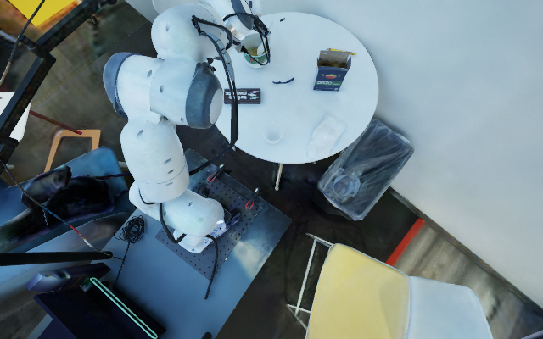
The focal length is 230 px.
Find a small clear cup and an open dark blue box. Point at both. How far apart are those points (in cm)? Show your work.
Small clear cup: at (274, 130), depth: about 94.1 cm
Open dark blue box: at (326, 68), depth: about 85.6 cm
Difference in the image plane: about 29.0 cm
Depth difference = 94.1 - 85.6 = 8.5 cm
Distance = sqrt(difference in the image plane^2 + depth difference^2) = sqrt(29.0^2 + 8.5^2) = 30.2 cm
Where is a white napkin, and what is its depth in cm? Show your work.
Location: (328, 128)
Edge pixels: (312, 157), (336, 118)
Size in the image = sqrt((336 - 312)^2 + (157 - 118)^2) = 46 px
Physical size: about 19.3 cm
Distance from the camera = focal length * physical size / size in the image = 230 * 19.3 / 46 = 96.5 cm
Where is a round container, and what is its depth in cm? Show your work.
Location: (343, 187)
Edge pixels: (333, 186), (355, 186)
Size in the image = 355 - 333 = 22 px
Physical size: about 16.2 cm
Distance from the camera = focal length * physical size / size in the image = 230 * 16.2 / 22 = 169.4 cm
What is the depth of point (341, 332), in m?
1.007
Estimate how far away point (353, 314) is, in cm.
103.1
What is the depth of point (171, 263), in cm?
96.8
